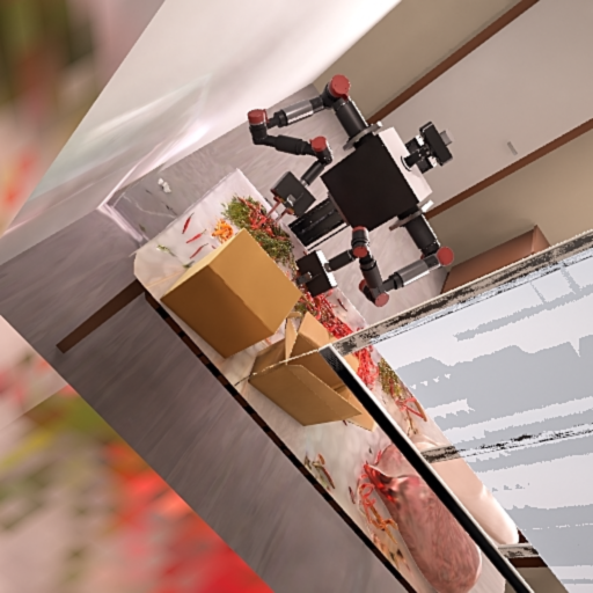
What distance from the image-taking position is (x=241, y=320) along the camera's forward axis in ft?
4.473

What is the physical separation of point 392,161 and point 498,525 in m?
1.392

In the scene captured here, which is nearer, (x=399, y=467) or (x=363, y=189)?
(x=399, y=467)

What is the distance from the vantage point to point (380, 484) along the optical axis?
1.723 meters

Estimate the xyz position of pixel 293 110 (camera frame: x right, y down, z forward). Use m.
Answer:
(-0.011, -0.695, 1.892)

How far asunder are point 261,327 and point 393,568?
980 millimetres

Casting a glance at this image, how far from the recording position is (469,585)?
69.09 inches

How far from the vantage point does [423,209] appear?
1.888 meters

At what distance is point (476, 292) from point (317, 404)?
0.654m

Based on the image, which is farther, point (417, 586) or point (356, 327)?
point (356, 327)

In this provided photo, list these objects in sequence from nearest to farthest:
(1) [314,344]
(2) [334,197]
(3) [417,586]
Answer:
(1) [314,344], (3) [417,586], (2) [334,197]

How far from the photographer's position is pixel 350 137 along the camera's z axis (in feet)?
6.321

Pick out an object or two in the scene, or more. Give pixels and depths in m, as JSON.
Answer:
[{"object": "red chilies", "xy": [371, 487], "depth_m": 1.727}, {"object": "brown cardboard box", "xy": [261, 295], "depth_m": 1.355}]

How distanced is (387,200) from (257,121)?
0.561m

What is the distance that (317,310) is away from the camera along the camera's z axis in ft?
6.165

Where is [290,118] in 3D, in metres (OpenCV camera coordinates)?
(-0.024, -0.665, 1.892)

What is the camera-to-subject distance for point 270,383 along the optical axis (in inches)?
59.34

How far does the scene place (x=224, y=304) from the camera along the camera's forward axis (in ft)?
4.423
